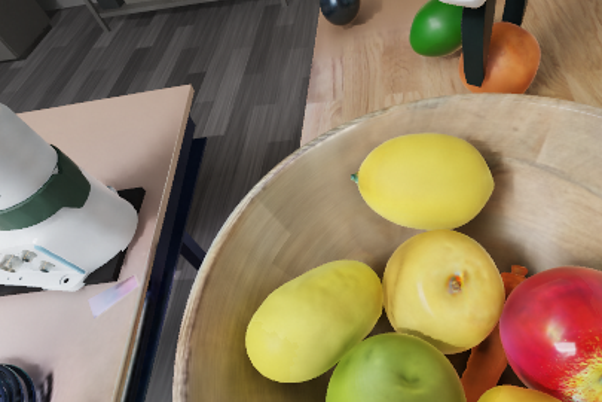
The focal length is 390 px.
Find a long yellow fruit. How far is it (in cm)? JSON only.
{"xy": [281, 347], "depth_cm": 20.3}
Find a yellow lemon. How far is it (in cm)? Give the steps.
Position in the image: (436, 164)
Opposite edges: (387, 141), (467, 221)
Apparent size = √((467 − 387)² + (221 − 141)²) = 113 px
Actual size ≈ 7.3 cm
Distance from the camera = focal length × actual size ÷ apparent size = 390 × 7.3 ÷ 113 = 25.2 cm
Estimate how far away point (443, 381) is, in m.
0.200
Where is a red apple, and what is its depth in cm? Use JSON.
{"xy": [596, 368], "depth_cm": 18.8}
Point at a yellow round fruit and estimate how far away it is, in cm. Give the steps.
Position in the image: (445, 285)
Opposite edges: (386, 263), (500, 315)
Apparent size = √((500 − 386)² + (315 − 263)²) = 125 px
Actual size ≈ 7.5 cm
Distance from the camera = focal length × actual size ÷ apparent size = 390 × 7.5 ÷ 125 = 23.4 cm
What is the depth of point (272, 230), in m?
0.271
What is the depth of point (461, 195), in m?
0.240
